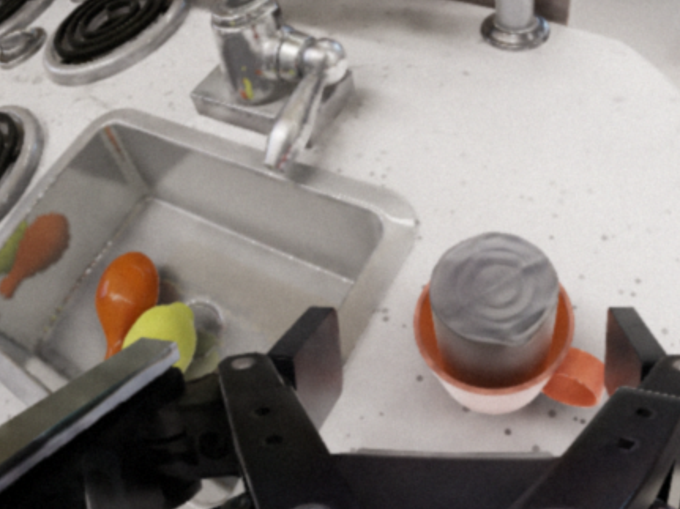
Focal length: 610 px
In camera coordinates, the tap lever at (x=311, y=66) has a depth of 30cm.
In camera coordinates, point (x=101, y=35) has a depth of 44cm.
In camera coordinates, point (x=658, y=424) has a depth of 7cm.
